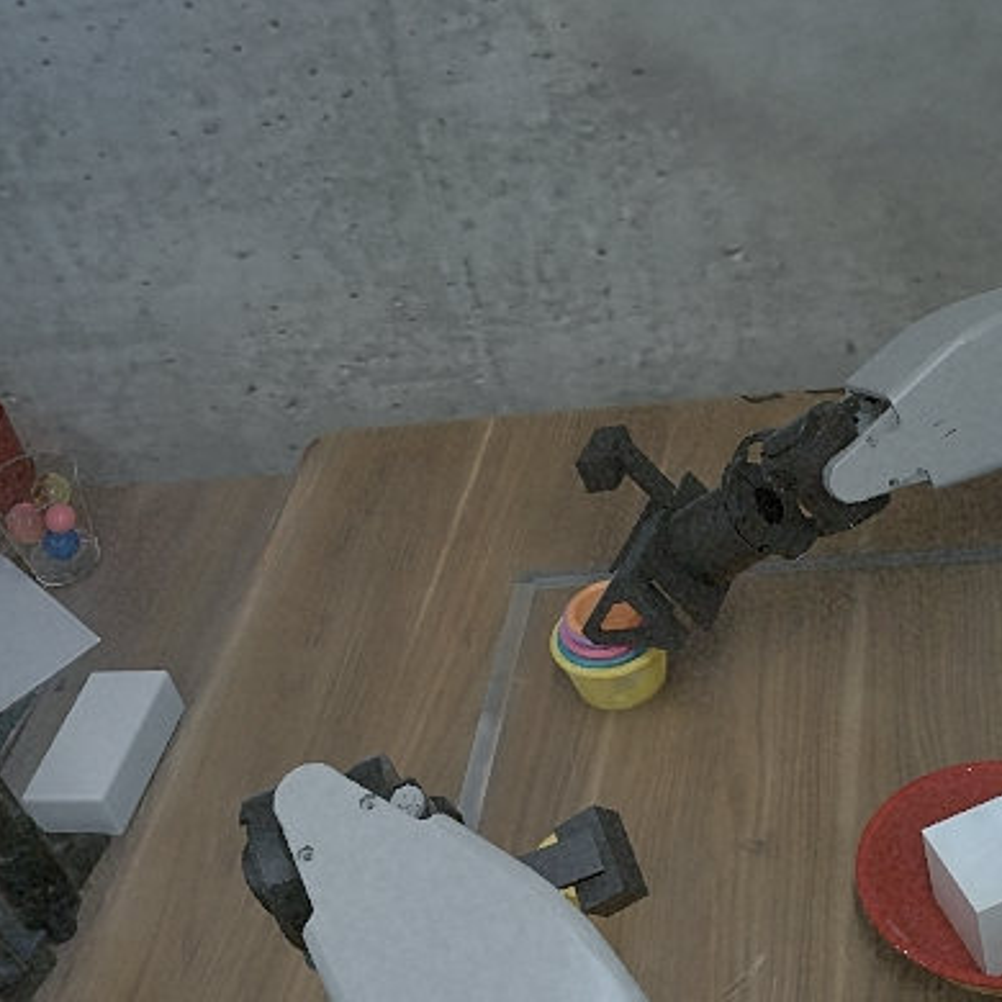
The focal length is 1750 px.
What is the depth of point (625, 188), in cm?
142.5
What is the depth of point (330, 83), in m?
1.421
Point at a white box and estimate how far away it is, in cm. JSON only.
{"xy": [80, 774], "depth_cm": 135.5}
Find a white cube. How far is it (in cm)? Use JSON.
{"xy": [982, 877], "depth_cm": 98.4}
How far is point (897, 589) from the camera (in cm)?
128.7
